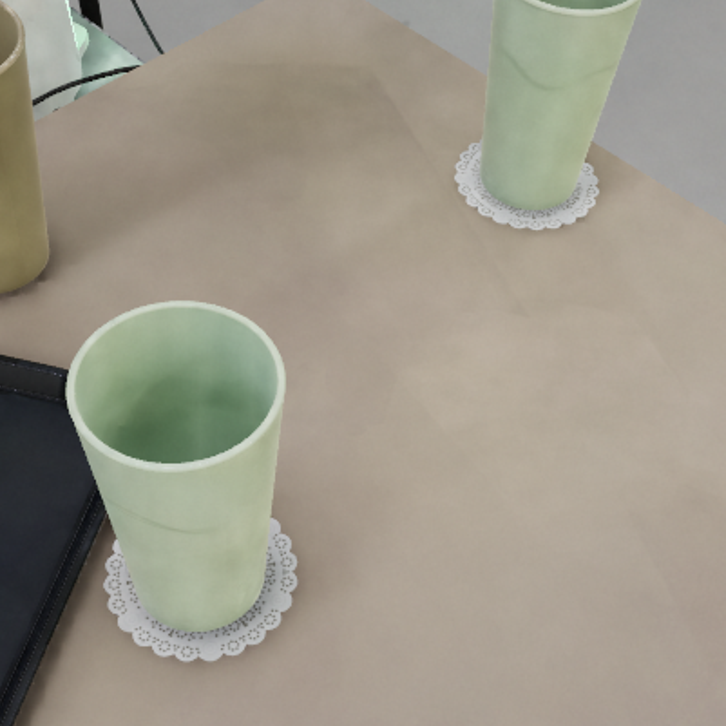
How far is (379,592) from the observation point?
1.997 feet

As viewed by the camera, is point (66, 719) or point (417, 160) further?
point (417, 160)

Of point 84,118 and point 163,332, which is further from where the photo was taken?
point 84,118

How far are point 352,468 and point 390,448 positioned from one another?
0.085ft

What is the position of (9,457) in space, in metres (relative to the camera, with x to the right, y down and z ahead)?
(-0.192, 0.051, 0.646)

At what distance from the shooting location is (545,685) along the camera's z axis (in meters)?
0.580

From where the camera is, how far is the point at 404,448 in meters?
0.668

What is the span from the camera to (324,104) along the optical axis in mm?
858

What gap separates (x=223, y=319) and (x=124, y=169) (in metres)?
0.328

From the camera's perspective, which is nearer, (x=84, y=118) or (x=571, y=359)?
(x=571, y=359)

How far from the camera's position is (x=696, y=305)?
0.752m

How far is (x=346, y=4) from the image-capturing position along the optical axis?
937mm

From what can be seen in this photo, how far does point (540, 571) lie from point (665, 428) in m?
0.128

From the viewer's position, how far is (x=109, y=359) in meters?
0.509

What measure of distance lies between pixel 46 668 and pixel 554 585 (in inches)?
10.26

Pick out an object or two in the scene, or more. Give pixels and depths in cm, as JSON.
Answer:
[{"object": "green cup", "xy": [191, 382], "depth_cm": 54.4}, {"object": "white coaster", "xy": [496, 210], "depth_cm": 79.5}]

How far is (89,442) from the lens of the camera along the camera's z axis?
0.463 metres

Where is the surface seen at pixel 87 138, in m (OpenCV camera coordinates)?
(-0.188, -0.153, 0.821)
